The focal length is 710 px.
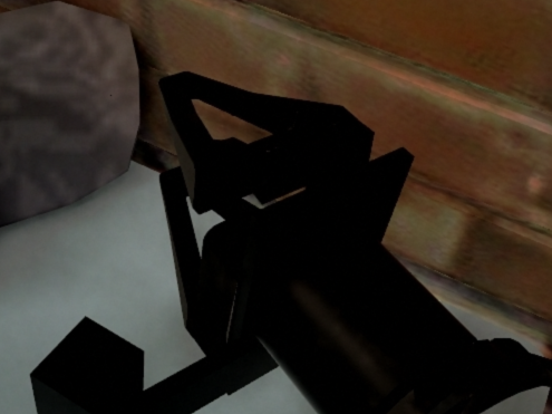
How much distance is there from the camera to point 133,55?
0.349 m

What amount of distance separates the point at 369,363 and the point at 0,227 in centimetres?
24.2

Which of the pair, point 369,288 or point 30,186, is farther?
point 30,186

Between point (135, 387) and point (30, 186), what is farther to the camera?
point (30, 186)

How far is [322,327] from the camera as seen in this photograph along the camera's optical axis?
0.743ft

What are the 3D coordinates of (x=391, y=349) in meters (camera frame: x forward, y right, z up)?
(0.217, 0.035, -0.044)

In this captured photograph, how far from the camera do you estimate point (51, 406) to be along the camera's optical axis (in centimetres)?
20.6

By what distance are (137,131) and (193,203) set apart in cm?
13.1

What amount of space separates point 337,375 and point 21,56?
0.228 meters

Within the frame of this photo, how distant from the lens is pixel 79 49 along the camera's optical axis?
0.351 m

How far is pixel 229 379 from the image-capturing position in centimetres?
23.3

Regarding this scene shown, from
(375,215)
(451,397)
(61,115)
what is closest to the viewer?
(451,397)

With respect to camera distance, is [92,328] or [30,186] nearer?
[92,328]

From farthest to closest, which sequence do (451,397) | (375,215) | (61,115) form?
(61,115) > (375,215) > (451,397)

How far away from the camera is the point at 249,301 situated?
23.8cm

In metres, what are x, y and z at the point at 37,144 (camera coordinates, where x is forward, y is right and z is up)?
(0.360, -0.123, 0.032)

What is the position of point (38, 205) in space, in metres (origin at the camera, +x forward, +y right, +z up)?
(0.378, -0.128, 0.001)

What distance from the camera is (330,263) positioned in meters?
0.235

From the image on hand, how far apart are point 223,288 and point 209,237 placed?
20 mm

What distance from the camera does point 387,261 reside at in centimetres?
24.1

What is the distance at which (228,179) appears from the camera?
234 mm

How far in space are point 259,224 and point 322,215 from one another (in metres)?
0.027
